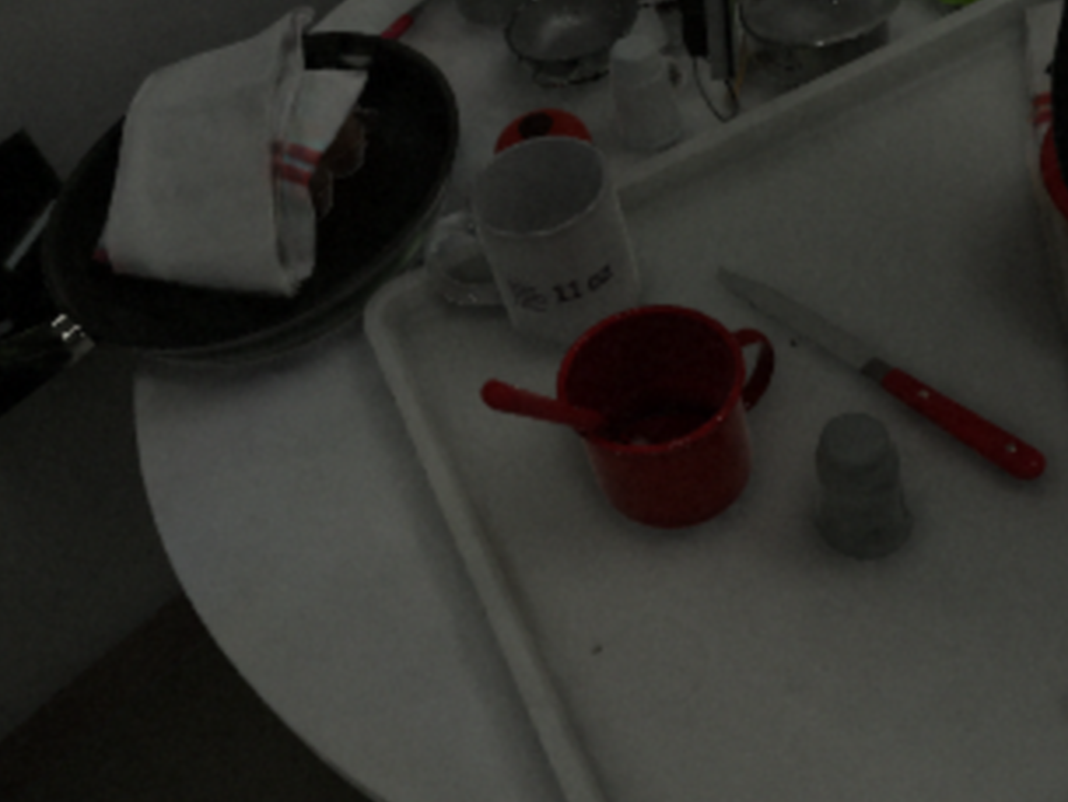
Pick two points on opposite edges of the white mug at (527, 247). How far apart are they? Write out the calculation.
True size ≈ 12.0 cm
Endpoints: (427, 274), (622, 222)
Size in the image = √((622 - 427)² + (274 - 222)²) = 202 px
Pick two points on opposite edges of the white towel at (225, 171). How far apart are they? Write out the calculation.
True size ≈ 18.1 cm
Endpoints: (193, 286), (265, 31)
Size in the image = √((265 - 193)² + (286 - 31)²) = 265 px
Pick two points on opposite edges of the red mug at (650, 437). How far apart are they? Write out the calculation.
True size ≈ 11.1 cm
Endpoints: (633, 521), (679, 305)
Size in the image = √((679 - 633)² + (521 - 305)²) = 221 px
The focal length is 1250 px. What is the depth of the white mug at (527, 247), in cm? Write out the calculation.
Depth = focal length × true size / size in the image = 1250 × 12.0 / 202 = 74.3 cm
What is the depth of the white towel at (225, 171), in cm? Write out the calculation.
Depth = focal length × true size / size in the image = 1250 × 18.1 / 265 = 85.4 cm
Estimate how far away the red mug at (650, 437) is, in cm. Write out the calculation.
Depth = focal length × true size / size in the image = 1250 × 11.1 / 221 = 62.8 cm
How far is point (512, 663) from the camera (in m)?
0.587
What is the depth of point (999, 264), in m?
0.678
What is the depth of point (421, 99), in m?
0.908
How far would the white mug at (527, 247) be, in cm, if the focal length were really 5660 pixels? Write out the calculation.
Depth = focal length × true size / size in the image = 5660 × 12.0 / 202 = 336.2 cm
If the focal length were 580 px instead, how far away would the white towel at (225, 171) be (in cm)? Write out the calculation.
Depth = focal length × true size / size in the image = 580 × 18.1 / 265 = 39.6 cm
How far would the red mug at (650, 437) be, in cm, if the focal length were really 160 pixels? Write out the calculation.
Depth = focal length × true size / size in the image = 160 × 11.1 / 221 = 8.0 cm
